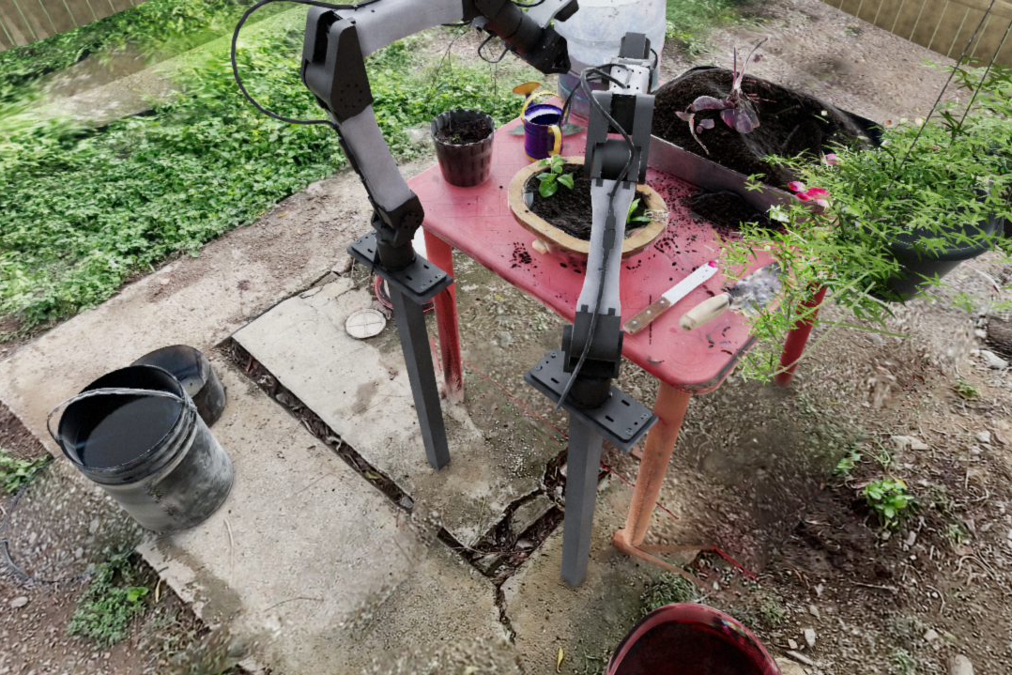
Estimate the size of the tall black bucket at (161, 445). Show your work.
Real span ≈ 41.5 cm
Endpoints: (95, 379), (193, 524)
Apparent span = sqrt((193 - 95)^2 + (524 - 379)^2) = 175 px
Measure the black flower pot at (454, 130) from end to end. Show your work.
Real span ≈ 16.3 cm
Endpoints: (455, 186), (464, 109)
Apparent span = sqrt((464 - 455)^2 + (186 - 109)^2) = 78 px
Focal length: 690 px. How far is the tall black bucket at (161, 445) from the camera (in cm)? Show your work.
Depth = focal length * real span / apparent span = 690 * 41.5 / 175 = 163.6 cm
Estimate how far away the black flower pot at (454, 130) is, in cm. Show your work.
Depth = focal length * real span / apparent span = 690 * 16.3 / 78 = 144.2 cm
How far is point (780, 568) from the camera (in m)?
1.654
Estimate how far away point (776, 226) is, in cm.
138.6
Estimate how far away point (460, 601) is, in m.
1.579
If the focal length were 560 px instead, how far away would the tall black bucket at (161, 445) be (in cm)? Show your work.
Depth = focal length * real span / apparent span = 560 * 41.5 / 175 = 132.8 cm
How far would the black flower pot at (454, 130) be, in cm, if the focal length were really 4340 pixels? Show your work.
Depth = focal length * real span / apparent span = 4340 * 16.3 / 78 = 906.9 cm
